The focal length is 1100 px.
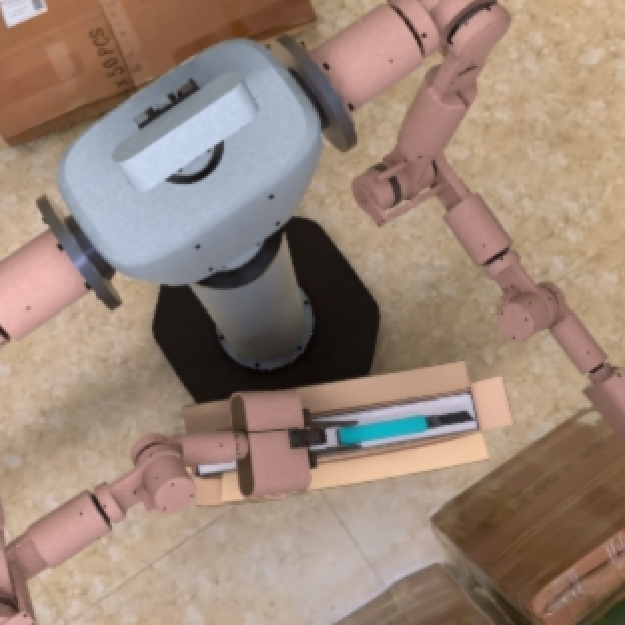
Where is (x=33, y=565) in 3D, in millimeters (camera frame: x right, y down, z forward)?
(-375, 340, 1469)

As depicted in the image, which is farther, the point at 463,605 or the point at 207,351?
the point at 207,351

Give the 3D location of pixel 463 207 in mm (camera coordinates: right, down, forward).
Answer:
(224, -158, 1664)

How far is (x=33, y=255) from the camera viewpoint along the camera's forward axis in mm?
1301

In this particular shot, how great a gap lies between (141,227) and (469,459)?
719 mm

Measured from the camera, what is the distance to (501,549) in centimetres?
196.5

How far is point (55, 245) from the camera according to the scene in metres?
1.301

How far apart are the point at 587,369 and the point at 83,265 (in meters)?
0.797

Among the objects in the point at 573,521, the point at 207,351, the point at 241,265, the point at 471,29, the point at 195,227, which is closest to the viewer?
the point at 195,227

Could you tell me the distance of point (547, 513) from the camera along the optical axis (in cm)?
196.9

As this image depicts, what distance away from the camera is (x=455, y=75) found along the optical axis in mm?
1417

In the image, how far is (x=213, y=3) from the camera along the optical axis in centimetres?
250.8

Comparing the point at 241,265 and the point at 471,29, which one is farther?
the point at 241,265

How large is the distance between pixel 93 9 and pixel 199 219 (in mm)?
1457

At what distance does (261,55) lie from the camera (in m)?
1.277

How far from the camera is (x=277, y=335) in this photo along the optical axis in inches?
83.60

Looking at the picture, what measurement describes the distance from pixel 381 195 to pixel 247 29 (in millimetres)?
1013

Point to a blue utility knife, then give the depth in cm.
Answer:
(357,433), 169.5 cm
